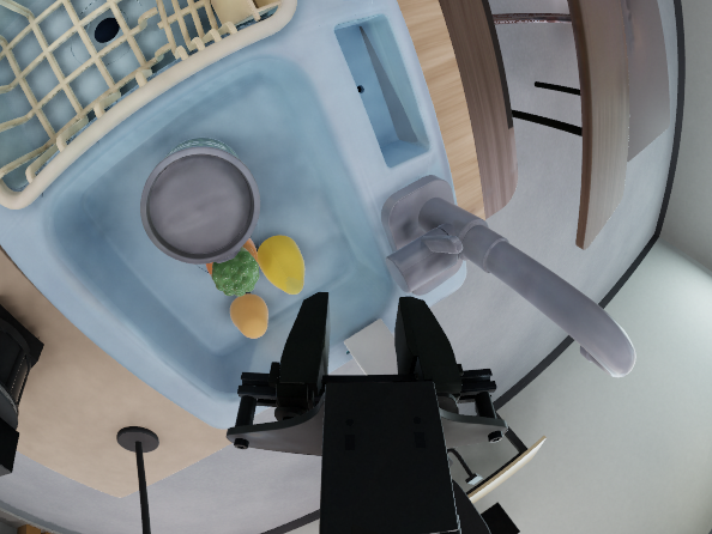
What is the Euclidean distance between the yellow dish rack at (224, 5) and the orange yellow toy food at (255, 320)?
[A] 0.150 metres
[B] 0.211 metres
[C] 0.107 metres
Answer:
B
Report the depth value at the gray toy faucet spout at (494, 258).
[A] 0.518 metres
[B] 0.157 metres
[C] 0.285 metres
[D] 0.940 metres
Answer:
B
how about the gray toy faucet knob at (440, 256), is it farther than 0.09 metres from the camera
[A] No
[B] Yes
Answer:
B
Check whether point (132, 73) lies at a greater depth than the orange yellow toy food at (255, 320).
[A] No
[B] Yes
Answer:
A
Which has the larger distance to the camera, point (293, 123) or the yellow dish rack at (224, 5)?
[A] point (293, 123)
[B] the yellow dish rack at (224, 5)
Answer:
A
Looking at this photo, what's the depth of point (183, 248)?
[A] 0.087 metres
[B] 0.161 metres
[C] 0.048 metres
Answer:
B
